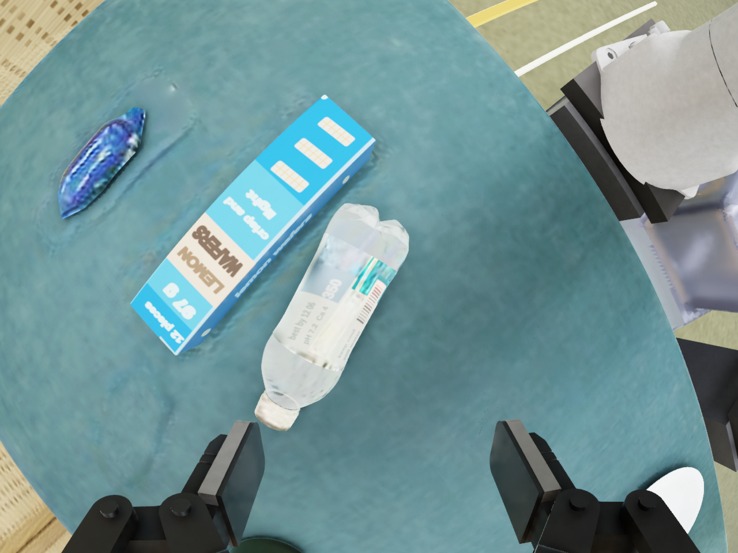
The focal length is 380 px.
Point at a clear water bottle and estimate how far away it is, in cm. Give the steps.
Position in the image: (366, 265)
Edge pixels: (296, 290), (364, 327)
Size in the image = sqrt((364 - 296)**2 + (327 - 290)**2) = 77 px
Real size ~ 5.2 cm
Distance from the camera = focal length * real size / size in the image = 380 * 5.2 / 77 = 25.7 cm
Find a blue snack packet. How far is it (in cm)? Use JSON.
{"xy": [109, 147], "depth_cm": 25.6}
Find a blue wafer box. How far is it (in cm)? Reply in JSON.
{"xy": [320, 147], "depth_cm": 24.7}
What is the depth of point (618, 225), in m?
0.315
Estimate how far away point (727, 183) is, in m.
0.322
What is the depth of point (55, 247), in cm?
27.8
